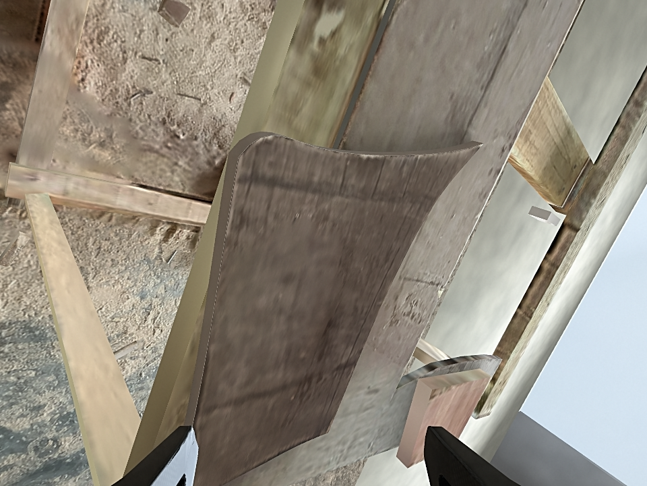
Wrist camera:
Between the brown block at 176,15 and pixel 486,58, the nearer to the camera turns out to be pixel 486,58.
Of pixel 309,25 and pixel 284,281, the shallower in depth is pixel 309,25.
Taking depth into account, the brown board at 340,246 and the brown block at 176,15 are 30.3 inches apart.
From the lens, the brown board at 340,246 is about 8.8 inches away.
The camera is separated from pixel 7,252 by 28.4 inches.
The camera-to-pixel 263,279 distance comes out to 7.7 inches.
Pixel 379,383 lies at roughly 13.8 inches from the camera.
